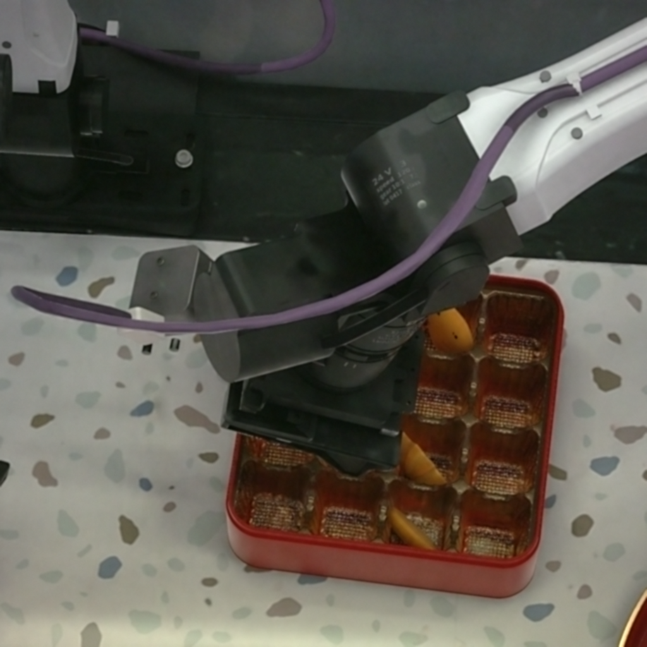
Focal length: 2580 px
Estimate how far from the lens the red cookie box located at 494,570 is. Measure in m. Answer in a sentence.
Looking through the camera, the red cookie box located at 494,570 is about 1.48 m away.
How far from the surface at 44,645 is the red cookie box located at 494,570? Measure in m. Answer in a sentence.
Between the red cookie box located at 494,570 and the surface at 44,645, the distance is 0.27 m.
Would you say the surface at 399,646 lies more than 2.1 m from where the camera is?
No
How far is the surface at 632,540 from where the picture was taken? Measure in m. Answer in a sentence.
Along the camera's viewing axis, the surface at 632,540 is 1.54 m out.
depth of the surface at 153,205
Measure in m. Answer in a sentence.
Measured from the camera, the surface at 153,205 is 1.62 m away.
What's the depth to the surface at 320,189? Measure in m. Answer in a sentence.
The surface at 320,189 appears at a camera distance of 1.64 m.
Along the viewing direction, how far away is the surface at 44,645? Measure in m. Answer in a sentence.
The surface at 44,645 is at a depth of 1.51 m.
